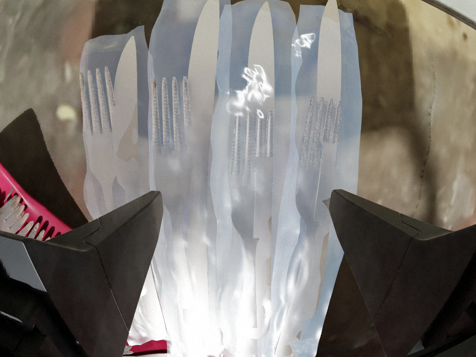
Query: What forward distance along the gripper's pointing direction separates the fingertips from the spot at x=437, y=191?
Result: 2.8 centimetres
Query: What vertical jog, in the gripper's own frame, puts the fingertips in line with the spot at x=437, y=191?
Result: 1.8 centimetres down
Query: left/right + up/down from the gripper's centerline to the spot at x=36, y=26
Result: 13.7 centimetres left; 9.1 centimetres up
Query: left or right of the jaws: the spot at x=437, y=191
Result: right
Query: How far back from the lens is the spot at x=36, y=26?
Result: 13.4 centimetres
